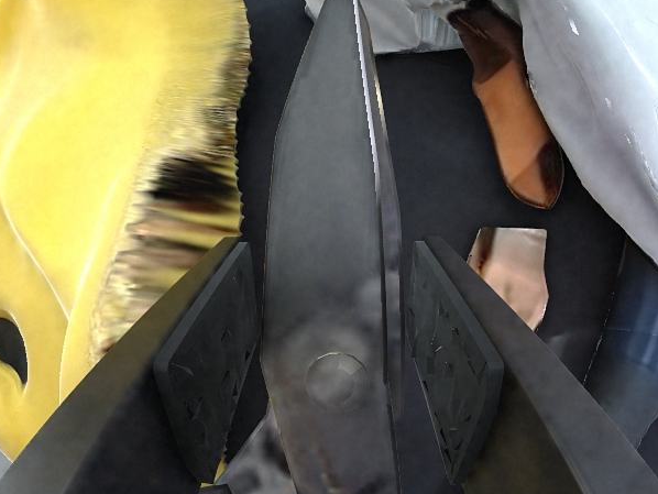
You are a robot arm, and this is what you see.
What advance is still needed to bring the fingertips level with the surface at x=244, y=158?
About 237 mm.
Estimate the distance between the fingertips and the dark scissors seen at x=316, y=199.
About 22 mm.
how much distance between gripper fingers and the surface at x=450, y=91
About 265 mm.
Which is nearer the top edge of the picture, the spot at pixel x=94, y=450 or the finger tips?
The finger tips.
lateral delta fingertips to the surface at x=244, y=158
79 mm to the left.
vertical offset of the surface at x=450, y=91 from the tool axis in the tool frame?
68 mm up.
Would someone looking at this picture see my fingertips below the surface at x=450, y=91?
Yes.
